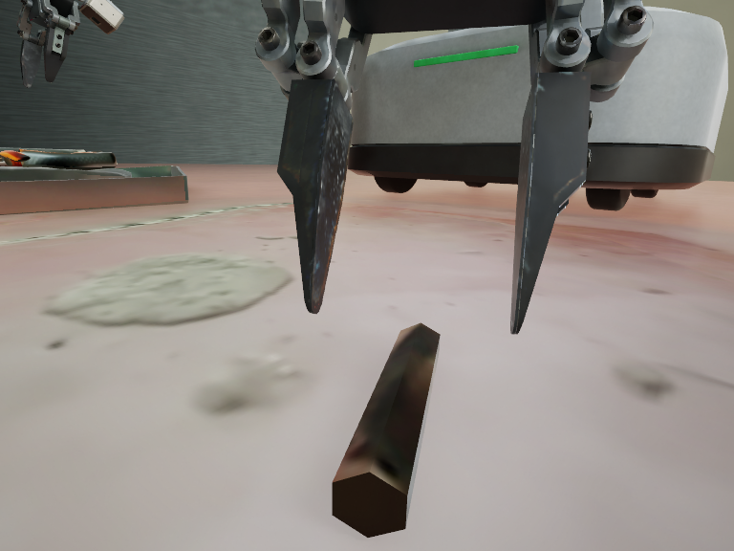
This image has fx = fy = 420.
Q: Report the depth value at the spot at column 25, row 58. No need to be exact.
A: The distance between the lens and the spot at column 25, row 58 is 0.58 metres.
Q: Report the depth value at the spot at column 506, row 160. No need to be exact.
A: The distance between the lens and the spot at column 506, row 160 is 0.58 metres.
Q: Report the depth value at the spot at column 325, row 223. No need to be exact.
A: The distance between the lens and the spot at column 325, row 223 is 0.11 metres.
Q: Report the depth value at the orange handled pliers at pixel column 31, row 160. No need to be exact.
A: The distance between the lens and the orange handled pliers at pixel column 31, row 160 is 0.54 metres.
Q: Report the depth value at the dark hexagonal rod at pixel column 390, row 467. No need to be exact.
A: The distance between the lens and the dark hexagonal rod at pixel column 390, row 467 is 0.08 metres.
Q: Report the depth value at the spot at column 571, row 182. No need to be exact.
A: The distance between the lens and the spot at column 571, row 182 is 0.09 metres.
